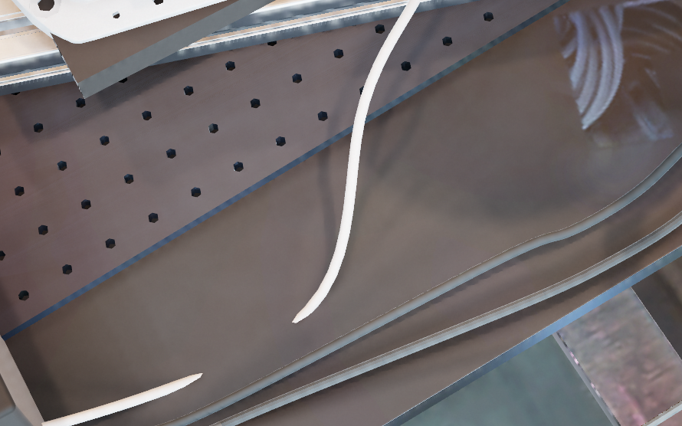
Q: What's the z-distance of the cord at (465, 328) from the camera?
A: 41.7 inches
Q: Now find how far the cord at (465, 328) is from the surface at (512, 224).
A: 2.6 inches
Q: distance camera the surface at (269, 37)
A: 44.2 inches
Q: Please estimate how far the surface at (477, 45) lies from the surface at (275, 299).
A: 6.7 inches
Q: Is the gap between the camera and the surface at (477, 45) smaller than 20 inches? Return a boolean.
A: false
Q: Estimate, in the real 3D scene, the distance from the surface at (530, 172) to the surface at (21, 299).
A: 10.5 inches
Q: The surface at (269, 37) and the surface at (183, 320): distance?
A: 6.1 inches
